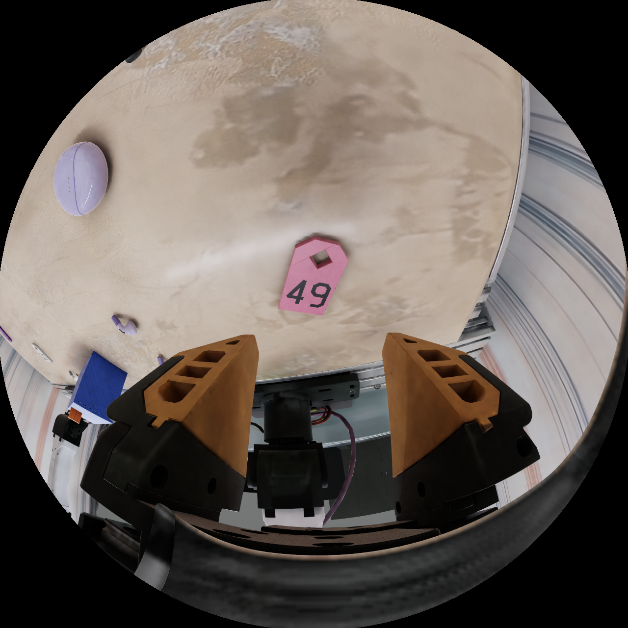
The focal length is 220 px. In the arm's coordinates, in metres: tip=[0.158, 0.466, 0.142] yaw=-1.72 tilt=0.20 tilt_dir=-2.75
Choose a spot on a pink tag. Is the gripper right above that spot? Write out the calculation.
Pink tag: pixel (297, 293)
Where the gripper would land: (311, 268)
Gap right in the picture ≈ -0.010 m
Gap up in the picture ≈ -0.021 m
Picture right, in the arm's axes = (cos(yaw), sin(yaw)) = (cos(-1.72), sin(-1.72)) = (-0.149, -0.989)
Picture up, in the arm's axes = (-sin(yaw), cos(yaw)) = (0.989, -0.149)
Move = gap right * picture right + gap up * picture up = -0.010 * (-0.149, -0.989) + (-0.021) * (0.989, -0.149) = (-0.019, 0.013) m
Goal = tip + move = (0.158, 0.466) + (-0.019, 0.013) = (0.139, 0.479) m
Length of the move = sqrt((-0.019)^2 + 0.013^2) = 0.023 m
Lined up (within 0.02 m)? 0.023 >= 0.02, so no
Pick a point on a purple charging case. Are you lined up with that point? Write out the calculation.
Purple charging case: pixel (100, 190)
Where the gripper would land: (311, 268)
Gap right in the picture ≈ -0.124 m
Gap up in the picture ≈ 0.085 m
Picture right, in the arm's axes = (cos(yaw), sin(yaw)) = (cos(-1.72), sin(-1.72)) = (-0.149, -0.989)
Picture up, in the arm's axes = (-sin(yaw), cos(yaw)) = (0.989, -0.149)
Move = gap right * picture right + gap up * picture up = -0.124 * (-0.149, -0.989) + 0.085 * (0.989, -0.149) = (0.103, 0.110) m
Goal = tip + move = (0.158, 0.466) + (0.103, 0.110) = (0.261, 0.576) m
Length of the move = sqrt(0.103^2 + 0.110^2) = 0.151 m
Lined up (within 0.02 m)? 0.151 >= 0.02, so no
